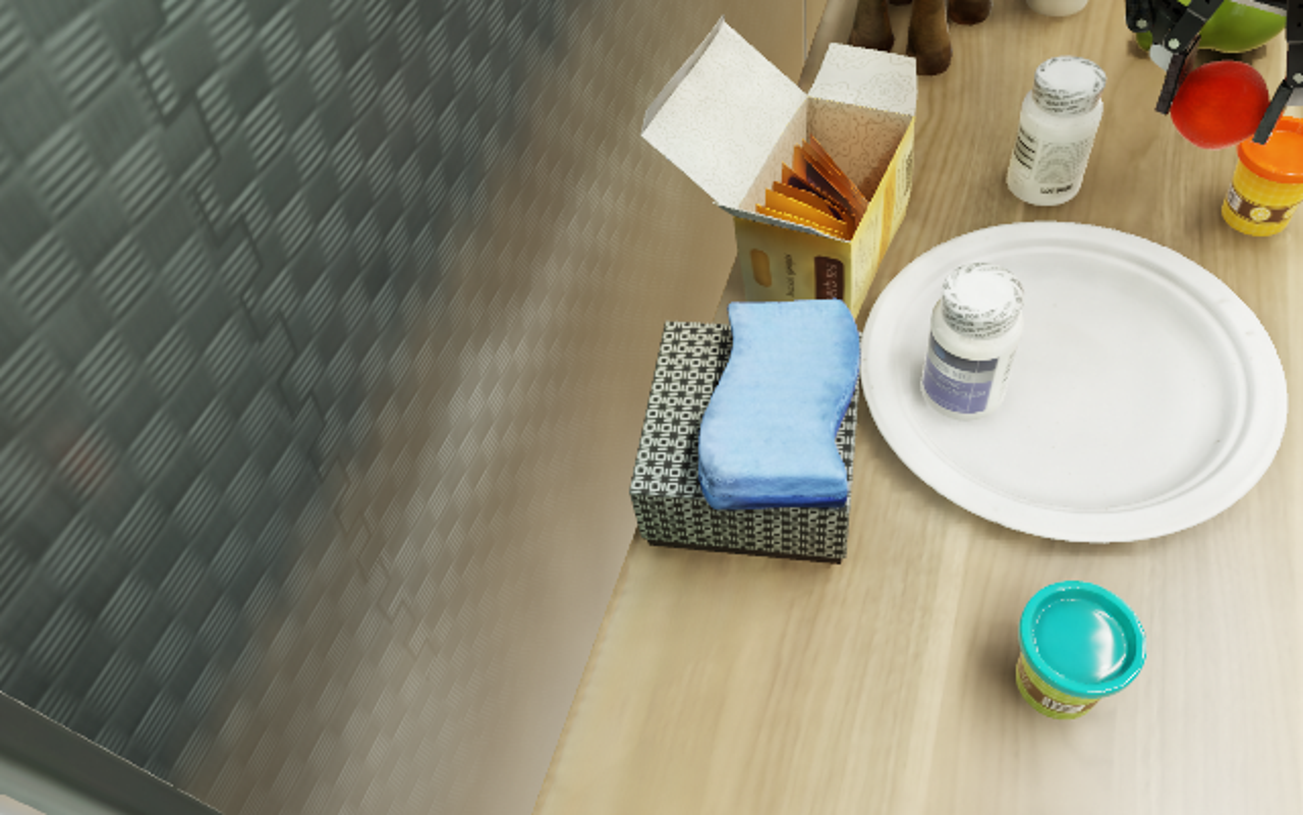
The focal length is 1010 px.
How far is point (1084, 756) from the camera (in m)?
0.456
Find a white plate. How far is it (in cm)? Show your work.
Location: (1116, 371)
Opposite edges: (861, 382), (1284, 382)
Span in the image = 1284 − 861 = 423 px
Actual span ≈ 21.7 cm
Depth = focal length × actual span ÷ span in the image = 1010 × 21.7 ÷ 423 = 51.8 cm
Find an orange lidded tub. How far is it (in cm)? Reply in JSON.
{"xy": [1271, 200], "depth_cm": 58.9}
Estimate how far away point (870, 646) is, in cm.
49.7
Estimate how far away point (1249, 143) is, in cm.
59.1
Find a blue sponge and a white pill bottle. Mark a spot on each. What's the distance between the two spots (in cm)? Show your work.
Blue sponge: pixel (807, 371), depth ≈ 49.7 cm
White pill bottle: pixel (1057, 166), depth ≈ 62.1 cm
Gap in the image plane ≈ 21.6 cm
Depth gap = 62.1 − 49.7 = 12.4 cm
Straight-line distance = √(gap in the image plane² + depth gap²) = √(21.6² + 12.4²) = 24.9 cm
